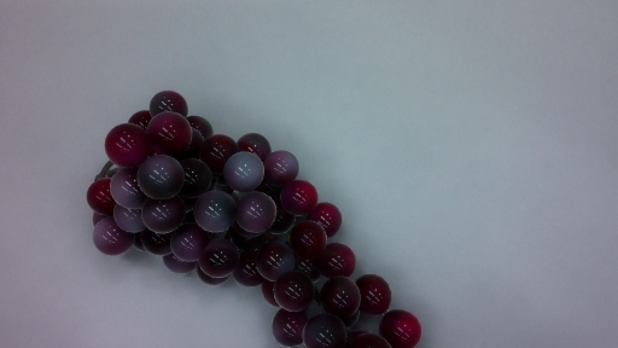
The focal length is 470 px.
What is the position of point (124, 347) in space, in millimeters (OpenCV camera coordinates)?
(-89, 84, 227)

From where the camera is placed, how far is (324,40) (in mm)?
297

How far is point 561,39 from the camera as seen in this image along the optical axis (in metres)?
0.293

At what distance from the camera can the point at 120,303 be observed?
23.5cm

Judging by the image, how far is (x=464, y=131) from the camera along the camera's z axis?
269 millimetres

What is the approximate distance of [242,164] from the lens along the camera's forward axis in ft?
0.669

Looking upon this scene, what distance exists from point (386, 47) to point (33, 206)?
0.737 feet

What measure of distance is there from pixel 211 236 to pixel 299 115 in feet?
0.282

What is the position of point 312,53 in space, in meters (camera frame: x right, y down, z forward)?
(0.002, -0.075, 0.294)

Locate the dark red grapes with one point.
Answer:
[147,141]

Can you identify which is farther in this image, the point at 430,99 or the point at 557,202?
the point at 430,99

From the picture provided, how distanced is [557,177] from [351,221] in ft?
0.377

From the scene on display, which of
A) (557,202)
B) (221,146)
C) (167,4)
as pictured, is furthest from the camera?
(167,4)

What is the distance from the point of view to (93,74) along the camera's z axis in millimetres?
292

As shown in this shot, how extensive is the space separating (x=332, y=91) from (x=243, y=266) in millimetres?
120

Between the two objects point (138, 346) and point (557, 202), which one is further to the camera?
point (557, 202)

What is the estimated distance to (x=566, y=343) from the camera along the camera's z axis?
0.222m

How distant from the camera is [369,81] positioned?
0.284 m
